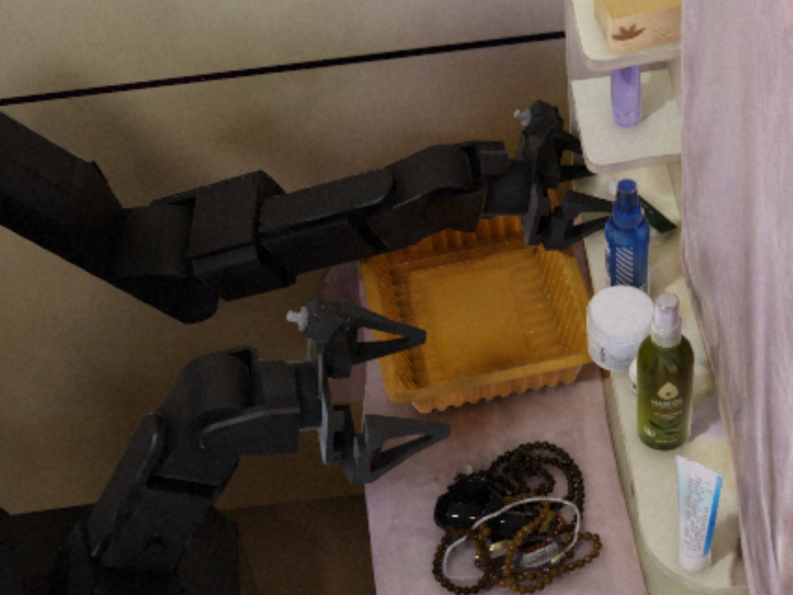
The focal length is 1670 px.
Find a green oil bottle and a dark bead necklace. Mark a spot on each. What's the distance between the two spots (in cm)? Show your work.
Green oil bottle: pixel (659, 372), depth ≈ 138.5 cm
Dark bead necklace: pixel (510, 471), depth ≈ 157.5 cm
Difference in the image plane ≈ 15.5 cm
Depth difference = 157.5 - 138.5 = 19.0 cm
Straight-line distance = √(difference in the image plane² + depth difference²) = √(15.5² + 19.0²) = 24.5 cm
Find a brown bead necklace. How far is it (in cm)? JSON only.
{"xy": [587, 558], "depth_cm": 150.5}
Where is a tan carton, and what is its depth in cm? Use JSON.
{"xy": [639, 0], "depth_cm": 141.9}
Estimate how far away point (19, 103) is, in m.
1.847
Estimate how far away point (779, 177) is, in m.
1.075
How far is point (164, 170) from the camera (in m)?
1.945
